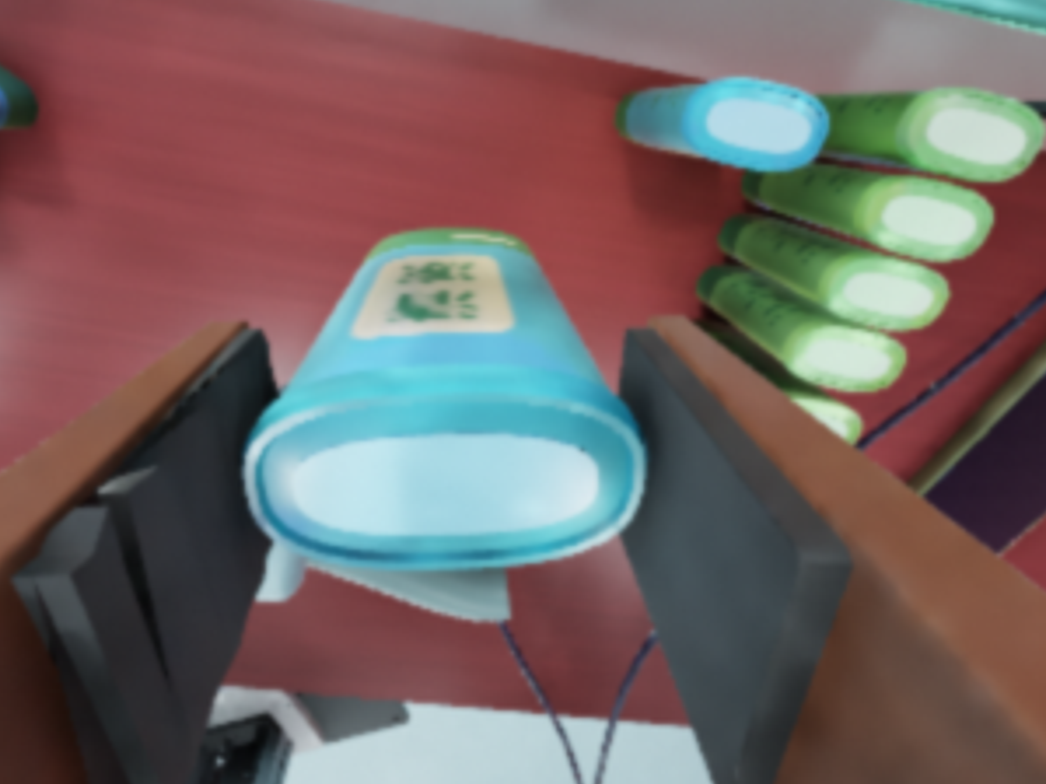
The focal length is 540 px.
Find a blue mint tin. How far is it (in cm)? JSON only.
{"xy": [397, 386], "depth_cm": 4.9}
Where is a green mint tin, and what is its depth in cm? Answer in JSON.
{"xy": [897, 211], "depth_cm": 15.9}
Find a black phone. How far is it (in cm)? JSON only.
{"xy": [1026, 477], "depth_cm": 28.2}
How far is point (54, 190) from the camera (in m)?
0.23
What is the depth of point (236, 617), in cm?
5.3
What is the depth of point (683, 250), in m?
0.24
